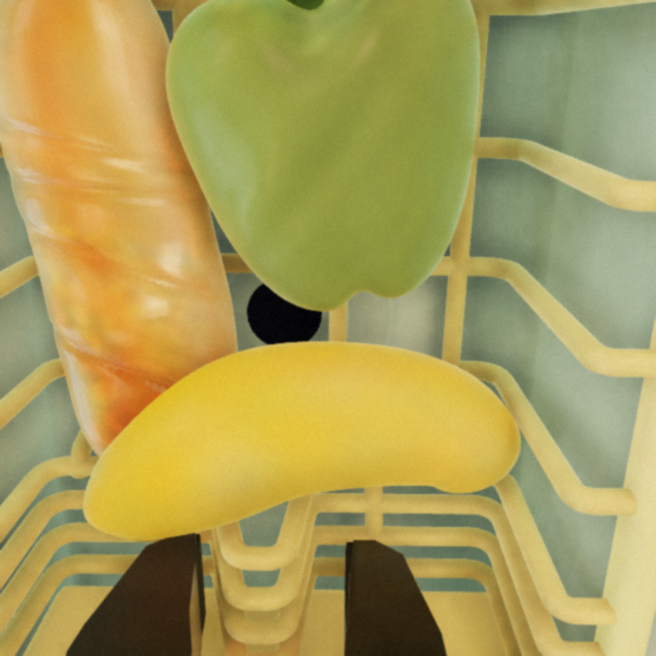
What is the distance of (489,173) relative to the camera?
153mm

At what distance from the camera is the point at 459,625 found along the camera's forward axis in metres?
0.161

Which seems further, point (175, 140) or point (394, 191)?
point (175, 140)

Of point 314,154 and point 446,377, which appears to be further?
point 446,377

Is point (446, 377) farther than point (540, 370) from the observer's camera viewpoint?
No

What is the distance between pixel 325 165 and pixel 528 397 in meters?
0.091

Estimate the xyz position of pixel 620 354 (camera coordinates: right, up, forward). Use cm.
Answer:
(4.3, -0.4, 10.5)

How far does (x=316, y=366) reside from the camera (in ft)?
0.414

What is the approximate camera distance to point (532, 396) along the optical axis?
0.167 m

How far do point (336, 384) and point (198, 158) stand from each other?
44 millimetres

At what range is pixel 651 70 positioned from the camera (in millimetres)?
113

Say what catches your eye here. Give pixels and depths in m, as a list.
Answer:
- green pepper [350, 135]: 0.100 m
- yellow toy banana [434, 423]: 0.130 m

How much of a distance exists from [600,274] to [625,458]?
0.109ft

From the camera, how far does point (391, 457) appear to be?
0.421 feet

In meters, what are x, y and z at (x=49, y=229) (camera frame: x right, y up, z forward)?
(-0.050, 0.018, 0.130)

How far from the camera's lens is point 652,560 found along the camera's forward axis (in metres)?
0.115

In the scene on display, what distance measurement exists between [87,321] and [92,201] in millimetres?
21

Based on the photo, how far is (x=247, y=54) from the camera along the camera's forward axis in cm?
9.4
